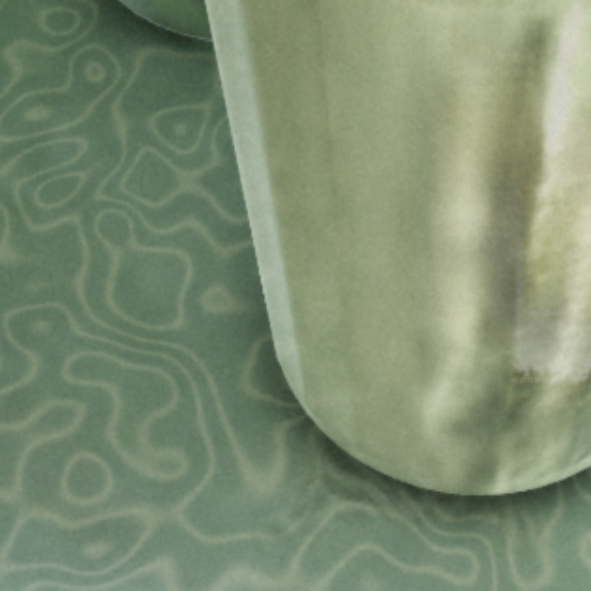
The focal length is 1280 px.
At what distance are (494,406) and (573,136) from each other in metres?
0.06

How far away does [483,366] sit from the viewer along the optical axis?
0.530 ft

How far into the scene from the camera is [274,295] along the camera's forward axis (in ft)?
0.60

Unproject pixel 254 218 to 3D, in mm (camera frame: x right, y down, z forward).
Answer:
(-5, -10, 170)

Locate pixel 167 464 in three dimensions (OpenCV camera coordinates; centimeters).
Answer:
(-2.1, 2.8, 21.2)

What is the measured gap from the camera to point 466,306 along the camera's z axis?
0.15m

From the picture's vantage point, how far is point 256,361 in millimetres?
220

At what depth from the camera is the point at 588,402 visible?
175 millimetres

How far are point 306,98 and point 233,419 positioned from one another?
0.10m

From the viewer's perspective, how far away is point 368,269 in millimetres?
149

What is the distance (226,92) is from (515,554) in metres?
0.09

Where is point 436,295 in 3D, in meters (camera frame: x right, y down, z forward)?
(0.016, 0.000, 0.147)

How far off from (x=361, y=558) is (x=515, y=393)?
0.156 feet

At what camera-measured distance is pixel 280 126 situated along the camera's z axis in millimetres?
137

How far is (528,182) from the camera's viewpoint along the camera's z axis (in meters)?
0.12

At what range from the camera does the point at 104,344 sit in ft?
0.73
